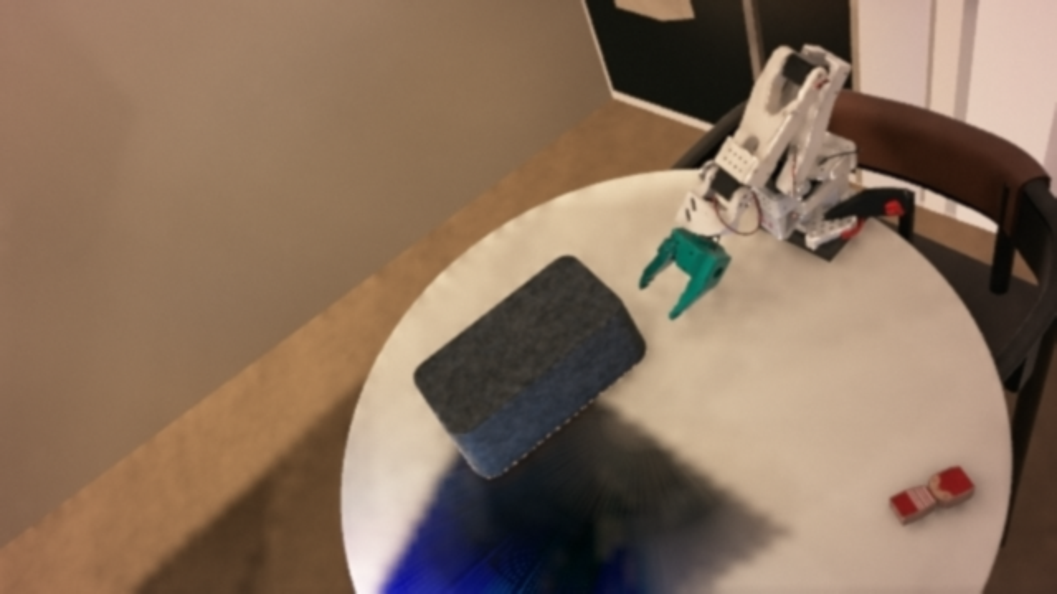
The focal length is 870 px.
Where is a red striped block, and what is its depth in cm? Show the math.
Location: (912, 502)
Endpoints: (893, 511), (969, 479)
Size in the image = sqrt((969 - 893)**2 + (511 - 479)**2) = 82 px
Physical size ~ 7.4 cm
Depth = focal length * physical size / size in the image = 870 * 7.4 / 82 = 78.5 cm
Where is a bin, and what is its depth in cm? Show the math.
Location: (519, 350)
Endpoints: (445, 430), (617, 297)
Size in the image = sqrt((617 - 445)**2 + (430 - 297)**2) = 217 px
Physical size ~ 23.5 cm
Depth = focal length * physical size / size in the image = 870 * 23.5 / 217 = 94.2 cm
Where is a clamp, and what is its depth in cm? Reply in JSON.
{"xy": [887, 200], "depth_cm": 96.6}
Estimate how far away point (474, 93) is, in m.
2.12
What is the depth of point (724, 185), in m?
0.90
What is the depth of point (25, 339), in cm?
185.6
